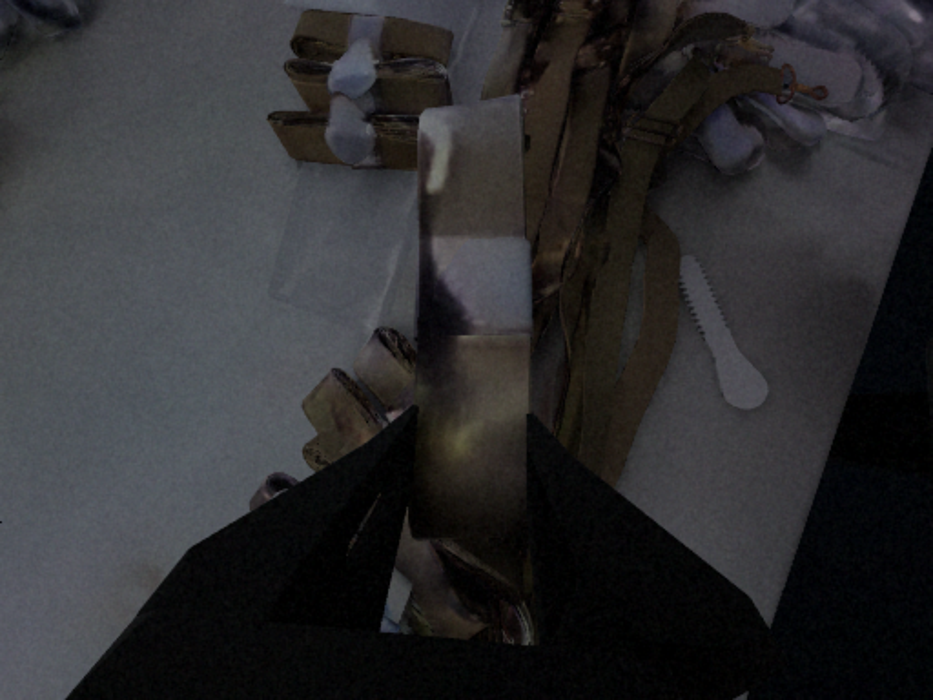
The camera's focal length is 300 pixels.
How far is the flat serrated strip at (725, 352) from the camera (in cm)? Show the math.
Real span ~ 16.6 cm
Edge pixels: (679, 268), (755, 408)
Apparent span = sqrt((755 - 679)**2 + (408 - 268)**2) = 159 px
Distance = focal length * real span / apparent span = 300 * 16.6 / 159 = 31.3 cm
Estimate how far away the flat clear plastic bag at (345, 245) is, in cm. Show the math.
Real span ~ 18.8 cm
Edge pixels: (326, 318), (366, 169)
Apparent span = sqrt((366 - 326)**2 + (318 - 169)**2) = 154 px
Distance = focal length * real span / apparent span = 300 * 18.8 / 154 = 36.6 cm
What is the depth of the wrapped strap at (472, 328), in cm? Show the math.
Real span ~ 17.5 cm
Edge pixels: (468, 537), (478, 102)
Apparent span = sqrt((478 - 468)**2 + (537 - 102)**2) = 435 px
Distance = focal length * real span / apparent span = 300 * 17.5 / 435 = 12.1 cm
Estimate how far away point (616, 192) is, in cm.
32.8
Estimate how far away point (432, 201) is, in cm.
12.3
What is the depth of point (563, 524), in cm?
6.5
